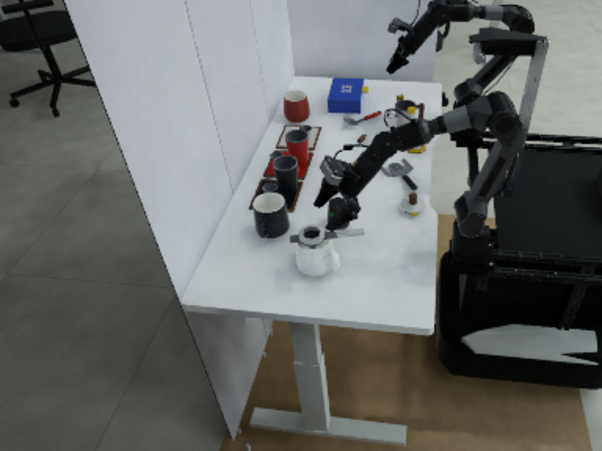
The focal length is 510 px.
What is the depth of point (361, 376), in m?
1.902
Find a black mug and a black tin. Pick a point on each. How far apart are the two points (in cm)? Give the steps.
Black mug: pixel (267, 202), depth ≈ 139.3 cm
Black tin: pixel (290, 163), depth ≈ 149.5 cm
Difference across the image ≈ 12.9 cm
Depth difference = 149.5 - 139.3 = 10.2 cm
Straight-line distance = √(difference across the image² + depth difference²) = √(12.9² + 10.2²) = 16.4 cm
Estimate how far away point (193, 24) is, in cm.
118.6
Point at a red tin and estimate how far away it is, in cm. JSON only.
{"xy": [297, 146], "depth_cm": 155.0}
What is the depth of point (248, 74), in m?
1.558
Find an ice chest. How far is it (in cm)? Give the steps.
Location: (347, 94)
Edge pixels: (327, 96), (363, 96)
Apparent size = 363 - 327 = 36 px
Actual size ≈ 12.9 cm
Depth = focal length · actual size / apparent size = 510 · 12.9 / 36 = 182.8 cm
